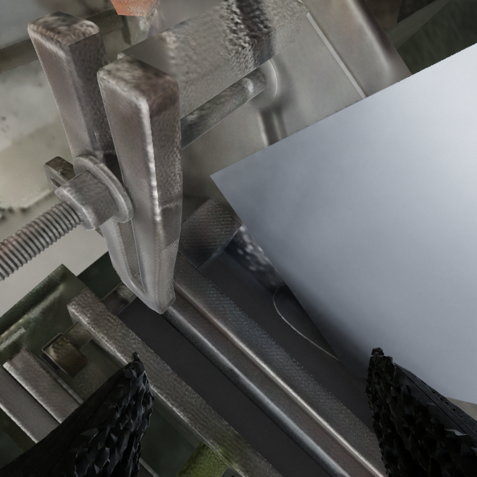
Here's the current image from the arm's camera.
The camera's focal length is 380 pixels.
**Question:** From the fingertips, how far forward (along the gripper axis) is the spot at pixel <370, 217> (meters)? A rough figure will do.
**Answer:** roughly 0.21 m

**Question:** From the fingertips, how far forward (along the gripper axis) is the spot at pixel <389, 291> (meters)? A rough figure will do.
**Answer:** roughly 0.22 m

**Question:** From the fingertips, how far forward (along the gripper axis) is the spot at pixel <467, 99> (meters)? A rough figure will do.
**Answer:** roughly 0.15 m

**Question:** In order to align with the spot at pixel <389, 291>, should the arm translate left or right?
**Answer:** right

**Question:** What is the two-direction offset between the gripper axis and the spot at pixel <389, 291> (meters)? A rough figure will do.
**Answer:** right by 0.14 m, down by 0.12 m

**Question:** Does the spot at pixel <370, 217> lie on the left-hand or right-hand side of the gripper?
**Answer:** right

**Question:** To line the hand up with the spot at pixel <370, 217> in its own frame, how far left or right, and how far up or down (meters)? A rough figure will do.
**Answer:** right by 0.10 m, down by 0.05 m

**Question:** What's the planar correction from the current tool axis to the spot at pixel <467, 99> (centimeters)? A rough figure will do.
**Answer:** right by 12 cm, up by 5 cm

